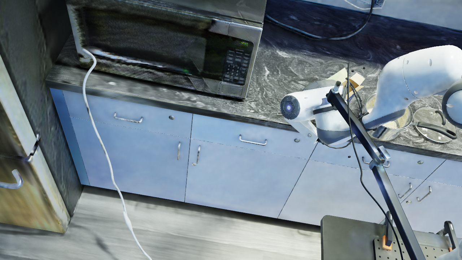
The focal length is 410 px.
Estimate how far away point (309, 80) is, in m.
1.63
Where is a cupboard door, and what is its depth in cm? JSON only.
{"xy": [241, 170], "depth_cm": 178.7}
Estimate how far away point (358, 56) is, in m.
1.75
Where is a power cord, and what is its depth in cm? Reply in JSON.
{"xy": [301, 31], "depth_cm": 178.0}
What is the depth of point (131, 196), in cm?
217.2
